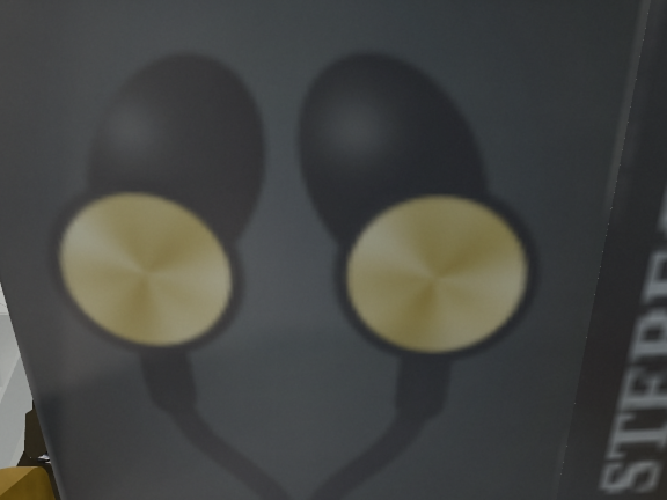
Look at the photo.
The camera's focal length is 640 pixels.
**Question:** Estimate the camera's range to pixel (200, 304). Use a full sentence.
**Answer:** The depth of pixel (200, 304) is 7.8 centimeters.

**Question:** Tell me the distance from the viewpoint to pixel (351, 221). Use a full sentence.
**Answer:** The distance between the lens and pixel (351, 221) is 7.1 centimeters.

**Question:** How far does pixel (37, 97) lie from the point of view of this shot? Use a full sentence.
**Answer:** The range from the camera to pixel (37, 97) is 6.7 centimeters.

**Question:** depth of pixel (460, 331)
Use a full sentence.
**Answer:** Pixel (460, 331) has a depth from the camera of 7.7 centimeters.

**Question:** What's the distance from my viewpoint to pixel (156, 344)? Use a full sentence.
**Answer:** The camera's distance to pixel (156, 344) comes out to 8.1 centimeters.

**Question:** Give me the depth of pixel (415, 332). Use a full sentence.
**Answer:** The range from the camera to pixel (415, 332) is 7.7 centimeters.

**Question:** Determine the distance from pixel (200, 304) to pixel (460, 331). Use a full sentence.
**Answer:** The distance from pixel (200, 304) to pixel (460, 331) is 3.1 centimeters.

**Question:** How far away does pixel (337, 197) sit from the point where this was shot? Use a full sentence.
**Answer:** The camera is separated from pixel (337, 197) by 7.0 centimeters.

